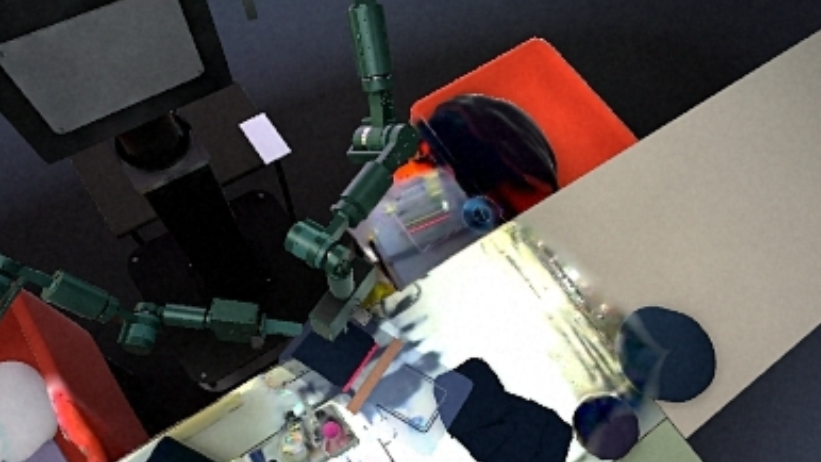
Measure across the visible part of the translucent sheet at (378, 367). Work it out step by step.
Actual size ≈ 18.3 cm
Endpoints: (351, 412), (396, 338)
Size in the image = √((396 - 351)² + (412 - 338)²) = 87 px
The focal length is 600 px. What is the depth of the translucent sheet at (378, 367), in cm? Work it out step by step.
Distance from the camera = focal length × actual size / size in the image = 600 × 18.3 / 87 = 126.2 cm
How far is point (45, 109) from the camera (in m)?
0.864
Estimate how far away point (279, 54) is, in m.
2.538
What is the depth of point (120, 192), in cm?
173.5
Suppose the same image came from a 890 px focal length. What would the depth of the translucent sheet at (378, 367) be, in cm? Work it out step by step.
Distance from the camera = focal length × actual size / size in the image = 890 × 18.3 / 87 = 187.2 cm
